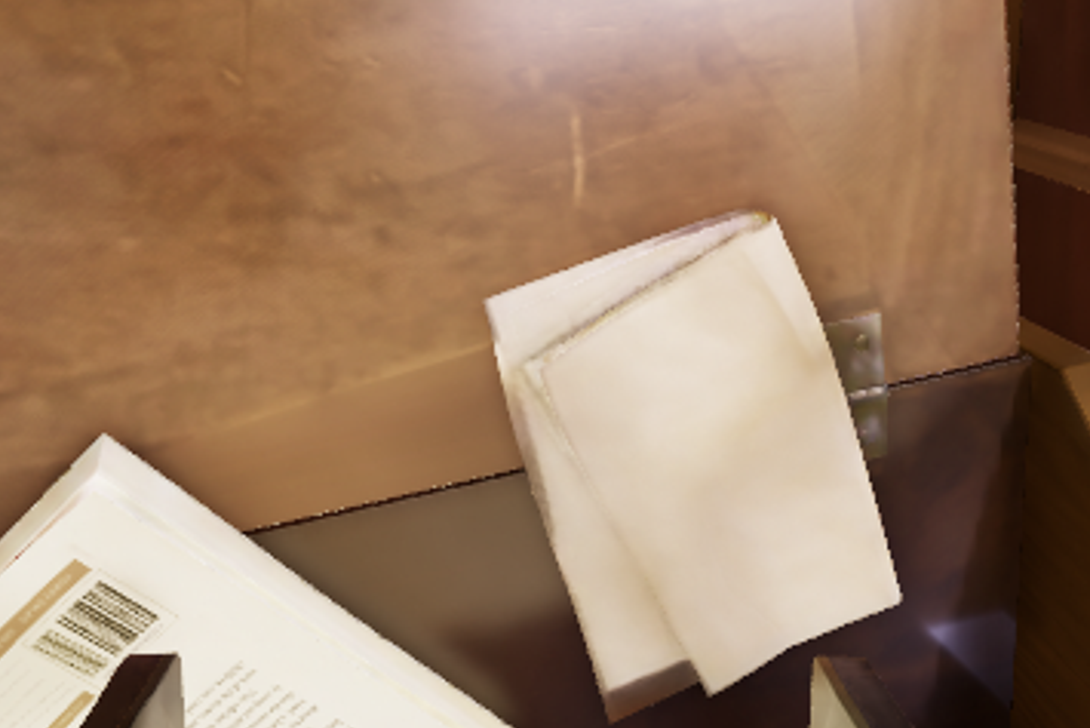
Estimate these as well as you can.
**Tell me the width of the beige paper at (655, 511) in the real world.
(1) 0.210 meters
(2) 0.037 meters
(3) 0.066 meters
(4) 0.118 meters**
(4) 0.118 meters

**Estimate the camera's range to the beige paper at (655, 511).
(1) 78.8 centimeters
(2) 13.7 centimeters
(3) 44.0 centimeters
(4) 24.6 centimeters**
(3) 44.0 centimeters

